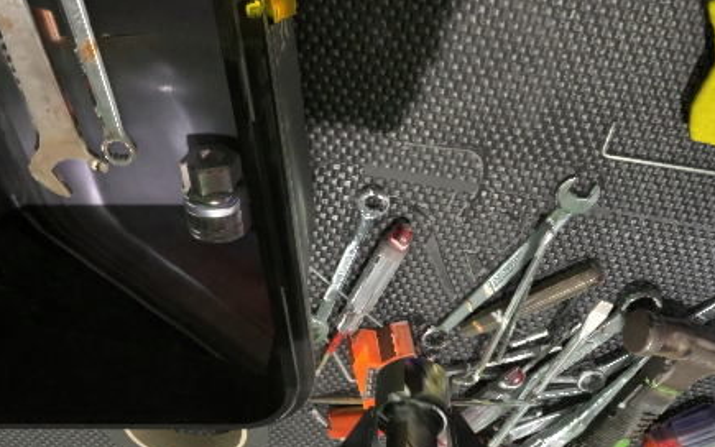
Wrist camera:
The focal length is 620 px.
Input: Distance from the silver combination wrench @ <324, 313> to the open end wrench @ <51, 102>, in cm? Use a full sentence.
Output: The straight-line distance between the open end wrench @ <51, 102> and the silver combination wrench @ <324, 313> is 17.2 centimetres.
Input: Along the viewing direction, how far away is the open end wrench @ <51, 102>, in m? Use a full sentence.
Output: In camera coordinates, the open end wrench @ <51, 102> has a depth of 0.293 metres.
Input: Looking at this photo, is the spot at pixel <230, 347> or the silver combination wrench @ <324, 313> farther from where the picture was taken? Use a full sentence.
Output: Ranking the spot at pixel <230, 347> and the silver combination wrench @ <324, 313> by depth, the farther comes out as the silver combination wrench @ <324, 313>.
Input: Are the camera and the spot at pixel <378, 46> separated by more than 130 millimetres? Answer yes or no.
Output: yes
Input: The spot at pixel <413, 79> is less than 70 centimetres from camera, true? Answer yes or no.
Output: yes
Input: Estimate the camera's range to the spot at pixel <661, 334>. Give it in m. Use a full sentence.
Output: The z-distance from the camera to the spot at pixel <661, 334> is 0.317 metres.
